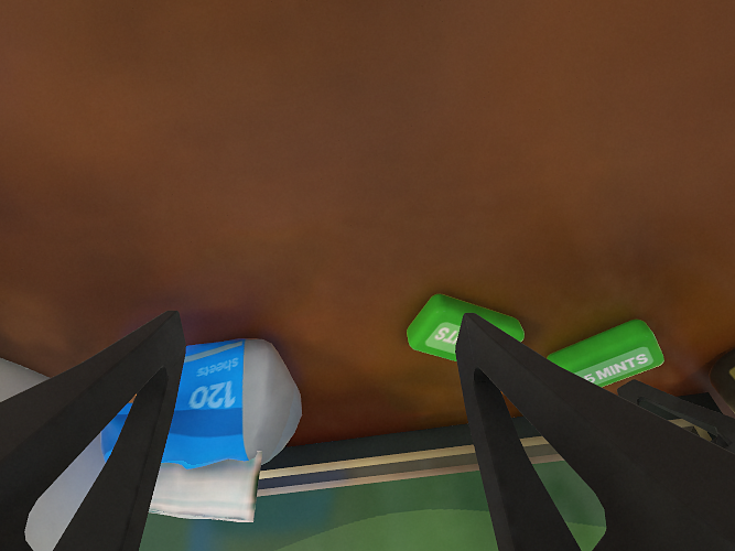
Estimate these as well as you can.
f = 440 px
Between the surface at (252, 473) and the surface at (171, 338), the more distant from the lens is the surface at (252, 473).
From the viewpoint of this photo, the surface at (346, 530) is 40.4 centimetres away.
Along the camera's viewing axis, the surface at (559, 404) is 7.6 centimetres out.
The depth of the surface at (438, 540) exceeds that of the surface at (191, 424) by 8.4 centimetres.
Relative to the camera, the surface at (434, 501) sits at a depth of 41.0 centimetres.
